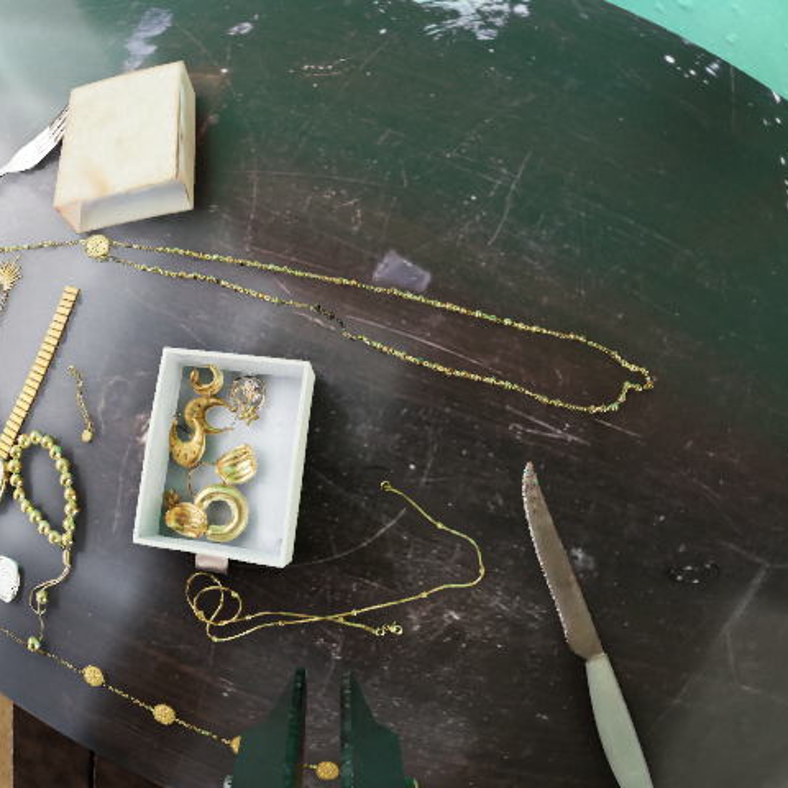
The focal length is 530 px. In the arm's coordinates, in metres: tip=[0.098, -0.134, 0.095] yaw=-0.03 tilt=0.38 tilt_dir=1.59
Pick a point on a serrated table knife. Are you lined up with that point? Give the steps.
Serrated table knife: pixel (606, 706)
Spot straight below the gripper: (331, 619)
Gap right in the picture: about 0.131 m
Gap up in the picture: about -0.052 m
Picture right, in the arm's axes = (cos(yaw), sin(yaw)) = (cos(-0.03), sin(-0.03)) = (1.000, -0.030)
Picture up, in the arm's axes = (-sin(yaw), cos(yaw)) = (0.030, 1.000)
Move = gap right * picture right + gap up * picture up = 0.131 * (1.000, -0.030) + (-0.052) * (0.030, 1.000) = (0.129, -0.056) m
New position = tip + move = (0.098, -0.134) + (0.129, -0.056) = (0.227, -0.190) m
Distance to move = sqrt(0.129^2 + (-0.056)^2) = 0.141 m
Lined up (within 0.02 m)? 0.141 >= 0.02, so no
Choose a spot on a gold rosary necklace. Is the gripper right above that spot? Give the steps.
Gold rosary necklace: pixel (96, 248)
Spot straight below the gripper: (331, 619)
Gap right in the picture: about -0.127 m
Gap up in the picture: about 0.179 m
Picture right, in the arm's axes = (cos(yaw), sin(yaw)) = (cos(-0.03), sin(-0.03)) = (1.000, -0.030)
Picture up, in the arm's axes = (-sin(yaw), cos(yaw)) = (0.030, 1.000)
Move = gap right * picture right + gap up * picture up = -0.127 * (1.000, -0.030) + 0.179 * (0.030, 1.000) = (-0.122, 0.183) m
New position = tip + move = (0.098, -0.134) + (-0.122, 0.183) = (-0.024, 0.049) m
Distance to move = sqrt((-0.122)^2 + 0.183^2) = 0.220 m
Lined up (within 0.02 m)? 0.220 >= 0.02, so no
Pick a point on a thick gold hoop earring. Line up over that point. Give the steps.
Thick gold hoop earring: pixel (220, 488)
Spot straight below the gripper: (331, 619)
Gap right in the picture: about -0.048 m
Gap up in the picture: about 0.058 m
Picture right, in the arm's axes = (cos(yaw), sin(yaw)) = (cos(-0.03), sin(-0.03)) = (1.000, -0.030)
Picture up, in the arm's axes = (-sin(yaw), cos(yaw)) = (0.030, 1.000)
Move = gap right * picture right + gap up * picture up = -0.048 * (1.000, -0.030) + 0.058 * (0.030, 1.000) = (-0.046, 0.059) m
New position = tip + move = (0.098, -0.134) + (-0.046, 0.059) = (0.052, -0.075) m
Distance to move = sqrt((-0.046)^2 + 0.059^2) = 0.075 m
Lined up before the move (within 0.02 m)? 0.075 >= 0.02, so no
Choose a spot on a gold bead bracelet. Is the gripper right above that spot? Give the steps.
Gold bead bracelet: pixel (68, 539)
Spot straight below the gripper: (331, 619)
Gap right in the picture: about -0.124 m
Gap up in the picture: about 0.029 m
Picture right, in the arm's axes = (cos(yaw), sin(yaw)) = (cos(-0.03), sin(-0.03)) = (1.000, -0.030)
Picture up, in the arm's axes = (-sin(yaw), cos(yaw)) = (0.030, 1.000)
Move = gap right * picture right + gap up * picture up = -0.124 * (1.000, -0.030) + 0.029 * (0.030, 1.000) = (-0.123, 0.033) m
New position = tip + move = (0.098, -0.134) + (-0.123, 0.033) = (-0.025, -0.101) m
Distance to move = sqrt((-0.123)^2 + 0.033^2) = 0.127 m
Lined up (within 0.02 m)? 0.127 >= 0.02, so no
